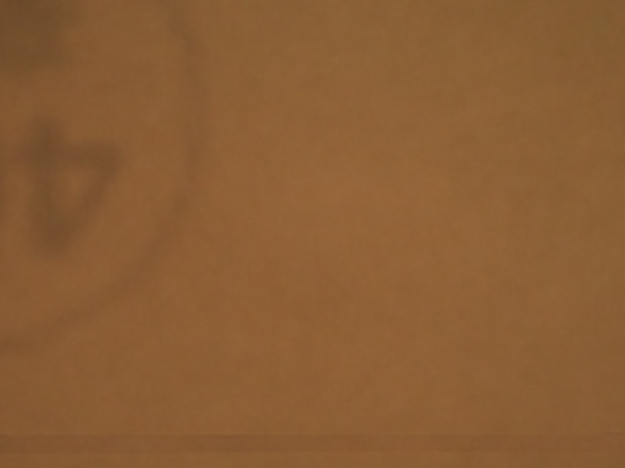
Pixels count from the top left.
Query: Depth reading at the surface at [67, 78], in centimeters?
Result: approx. 6.5 cm
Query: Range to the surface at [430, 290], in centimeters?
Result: approx. 6.5 cm
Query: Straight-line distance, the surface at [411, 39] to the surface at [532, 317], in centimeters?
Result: approx. 1.2 cm
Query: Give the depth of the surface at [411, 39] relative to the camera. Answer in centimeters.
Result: approx. 6.4 cm
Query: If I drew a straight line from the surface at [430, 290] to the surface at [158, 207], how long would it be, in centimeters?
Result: approx. 1.2 cm
